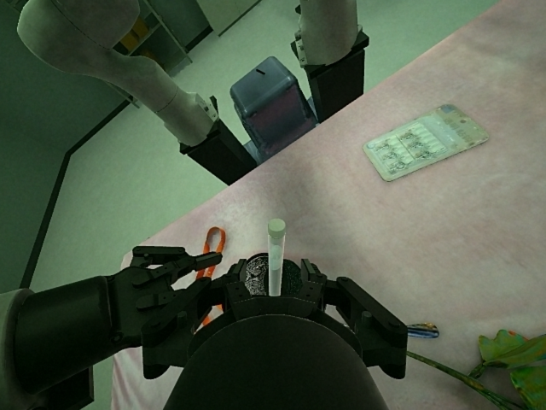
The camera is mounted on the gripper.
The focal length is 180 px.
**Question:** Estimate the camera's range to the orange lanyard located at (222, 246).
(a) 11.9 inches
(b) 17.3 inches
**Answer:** (b) 17.3 inches

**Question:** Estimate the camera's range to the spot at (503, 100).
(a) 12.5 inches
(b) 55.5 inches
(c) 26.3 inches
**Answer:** (a) 12.5 inches

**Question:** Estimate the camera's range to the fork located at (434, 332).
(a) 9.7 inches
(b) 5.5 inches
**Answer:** (a) 9.7 inches

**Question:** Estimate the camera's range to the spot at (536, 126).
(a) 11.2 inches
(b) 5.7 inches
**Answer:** (a) 11.2 inches

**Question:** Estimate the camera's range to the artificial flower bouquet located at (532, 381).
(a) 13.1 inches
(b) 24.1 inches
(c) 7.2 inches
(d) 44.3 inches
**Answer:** (c) 7.2 inches

